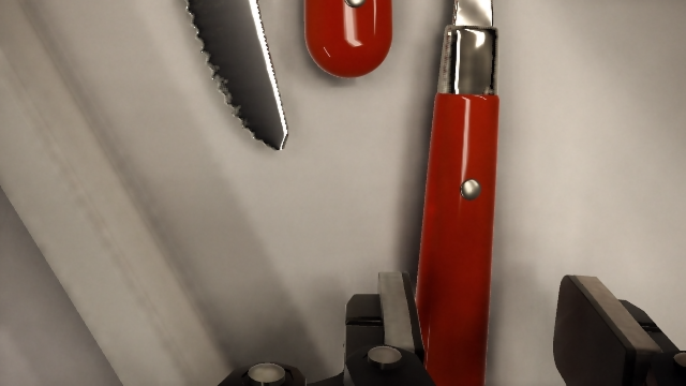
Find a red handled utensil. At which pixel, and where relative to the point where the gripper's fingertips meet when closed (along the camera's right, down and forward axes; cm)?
[461,203], offset (-0.4, -2.5, 0.0)

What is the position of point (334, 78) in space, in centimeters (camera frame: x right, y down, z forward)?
(-0.2, -2.5, 16.8)

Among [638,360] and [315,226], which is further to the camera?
[315,226]

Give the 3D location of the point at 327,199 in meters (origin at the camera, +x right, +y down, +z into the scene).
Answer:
(-0.004, 0.002, 0.173)

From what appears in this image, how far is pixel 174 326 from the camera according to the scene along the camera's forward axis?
0.502ft

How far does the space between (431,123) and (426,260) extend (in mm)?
31

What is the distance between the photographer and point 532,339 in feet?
0.62

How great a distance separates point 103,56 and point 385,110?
6.1 centimetres

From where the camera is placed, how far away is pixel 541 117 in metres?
0.18

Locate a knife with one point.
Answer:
(243, 76)

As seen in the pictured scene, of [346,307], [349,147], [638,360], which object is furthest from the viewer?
[349,147]

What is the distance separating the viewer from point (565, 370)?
160mm

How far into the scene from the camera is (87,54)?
15.7 cm

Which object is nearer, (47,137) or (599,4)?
(47,137)

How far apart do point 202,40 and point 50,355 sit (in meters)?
0.08

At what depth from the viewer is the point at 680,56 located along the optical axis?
18.2 centimetres

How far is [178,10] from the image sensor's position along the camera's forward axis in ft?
0.52

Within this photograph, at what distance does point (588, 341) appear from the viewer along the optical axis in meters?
0.15
